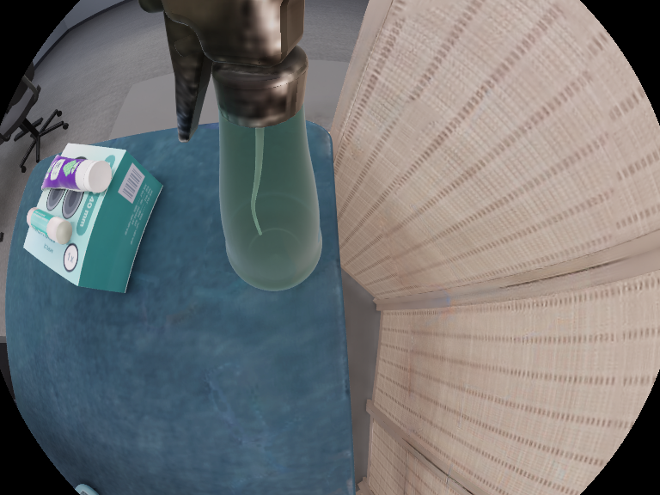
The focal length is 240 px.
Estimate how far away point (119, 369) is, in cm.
21.0
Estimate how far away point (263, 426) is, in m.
0.23
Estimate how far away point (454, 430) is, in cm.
41.4
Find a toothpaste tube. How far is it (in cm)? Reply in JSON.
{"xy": [70, 168], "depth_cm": 13.9}
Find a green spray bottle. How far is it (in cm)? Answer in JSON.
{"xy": [250, 166], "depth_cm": 8.3}
